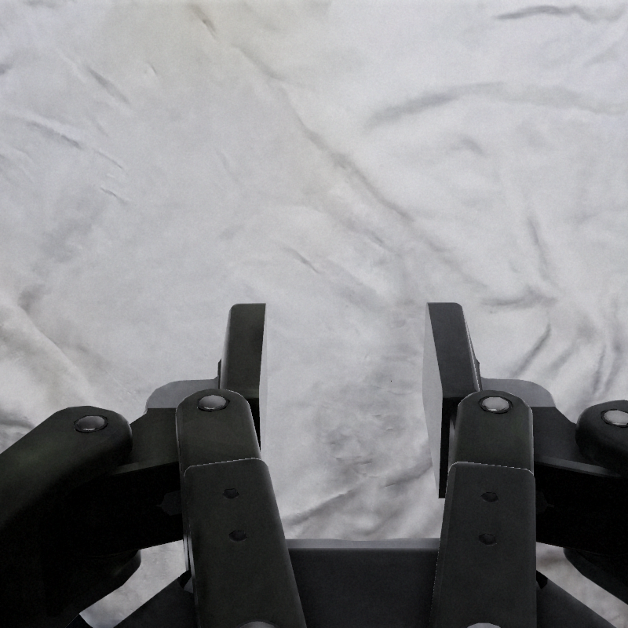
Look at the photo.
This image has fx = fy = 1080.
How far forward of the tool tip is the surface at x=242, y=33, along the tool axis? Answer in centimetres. 14.9cm
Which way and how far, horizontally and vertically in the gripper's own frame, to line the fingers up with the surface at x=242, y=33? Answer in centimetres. 3.0cm left, then 3.3cm up
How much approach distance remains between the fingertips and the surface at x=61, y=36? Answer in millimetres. 164mm
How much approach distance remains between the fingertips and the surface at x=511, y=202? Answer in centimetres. 12.6cm
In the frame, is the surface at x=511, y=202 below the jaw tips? No
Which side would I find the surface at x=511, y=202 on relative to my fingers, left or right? Right
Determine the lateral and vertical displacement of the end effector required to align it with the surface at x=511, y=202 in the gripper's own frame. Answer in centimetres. 5.4cm right, then 1.5cm down
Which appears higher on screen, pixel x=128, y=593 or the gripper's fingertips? The gripper's fingertips
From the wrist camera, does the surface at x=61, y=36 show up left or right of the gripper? Left
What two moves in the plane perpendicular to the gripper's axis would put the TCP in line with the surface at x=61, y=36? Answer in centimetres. 9.0cm left, then 2.9cm up
